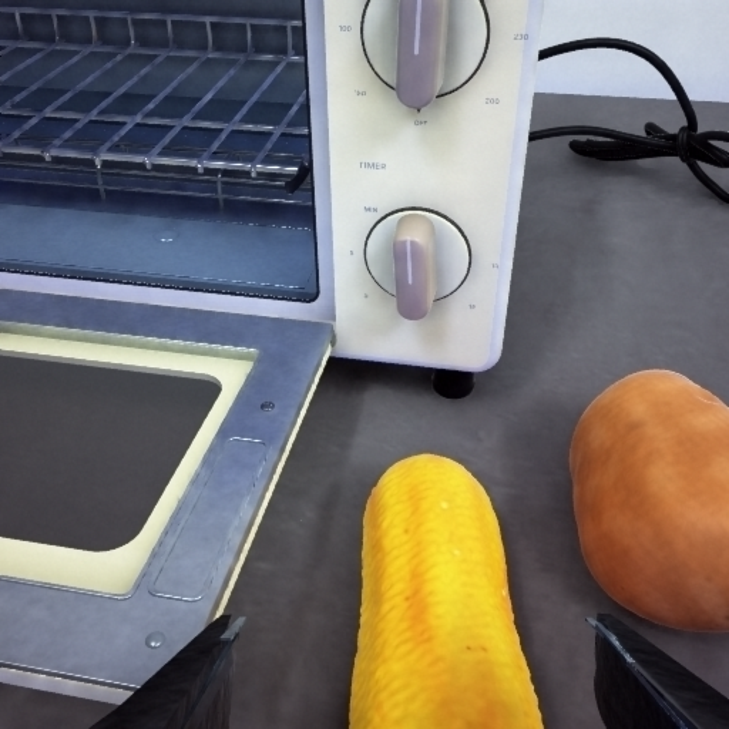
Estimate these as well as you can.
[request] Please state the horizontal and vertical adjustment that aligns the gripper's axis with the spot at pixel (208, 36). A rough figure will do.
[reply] Left 9 cm and up 14 cm.
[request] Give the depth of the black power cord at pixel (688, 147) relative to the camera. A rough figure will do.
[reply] Approx. 47 cm.
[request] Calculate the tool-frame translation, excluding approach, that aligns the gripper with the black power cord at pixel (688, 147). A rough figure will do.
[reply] Right 18 cm and up 8 cm.
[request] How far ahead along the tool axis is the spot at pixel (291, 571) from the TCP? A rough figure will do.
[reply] Approx. 10 cm.
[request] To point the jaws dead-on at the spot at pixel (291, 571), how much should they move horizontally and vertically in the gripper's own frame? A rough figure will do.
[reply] Left 4 cm and down 4 cm.
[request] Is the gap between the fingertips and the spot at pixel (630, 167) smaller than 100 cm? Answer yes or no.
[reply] Yes.
